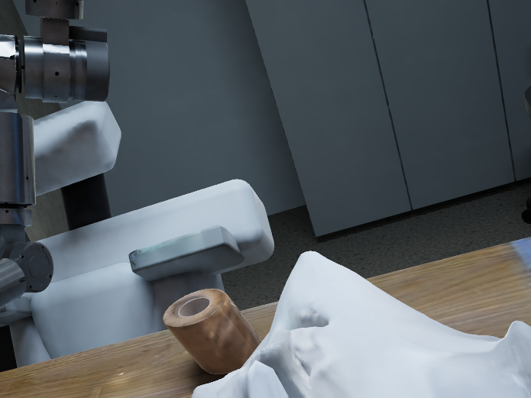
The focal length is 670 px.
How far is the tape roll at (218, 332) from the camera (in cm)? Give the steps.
Physical size ≈ 5.6 cm
Opposite edges: (187, 352), (239, 308)
Size in pixels = √((239 − 187)² + (352 − 308)²) = 68 px
Depth = focal length × physical size / size in pixels = 670 × 5.6 / 68 = 55.2 cm
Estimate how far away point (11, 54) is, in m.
0.807
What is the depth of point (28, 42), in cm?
81.8
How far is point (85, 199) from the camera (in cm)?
101.2
